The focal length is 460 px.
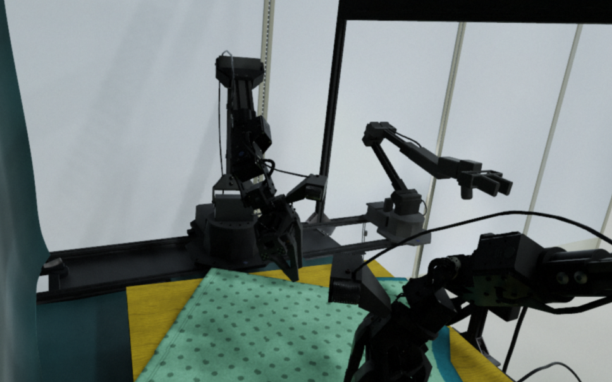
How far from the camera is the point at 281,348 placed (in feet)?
2.198

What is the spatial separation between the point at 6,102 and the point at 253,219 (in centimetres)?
54.8

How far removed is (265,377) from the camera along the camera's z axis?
24.01 inches

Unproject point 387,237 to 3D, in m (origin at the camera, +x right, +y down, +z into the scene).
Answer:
(0.231, 0.130, 1.292)

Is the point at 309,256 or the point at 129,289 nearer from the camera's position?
the point at 129,289

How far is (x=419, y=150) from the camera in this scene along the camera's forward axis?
4.168 feet

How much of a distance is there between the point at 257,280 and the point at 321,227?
545mm

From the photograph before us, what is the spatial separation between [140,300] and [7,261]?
236 mm

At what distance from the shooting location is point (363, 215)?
1.436 m

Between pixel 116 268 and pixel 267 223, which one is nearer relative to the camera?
pixel 267 223

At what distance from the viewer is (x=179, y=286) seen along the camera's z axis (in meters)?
0.812

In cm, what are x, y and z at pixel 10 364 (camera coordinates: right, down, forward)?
(-39.4, 23.1, 60.3)

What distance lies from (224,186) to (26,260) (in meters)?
0.424

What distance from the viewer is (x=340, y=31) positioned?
3.916 ft

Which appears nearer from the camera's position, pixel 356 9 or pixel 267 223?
pixel 267 223

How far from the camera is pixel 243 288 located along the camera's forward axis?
816 mm

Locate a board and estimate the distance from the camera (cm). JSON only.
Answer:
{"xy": [144, 316], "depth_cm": 71.9}

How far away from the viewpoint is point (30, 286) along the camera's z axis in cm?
87.9
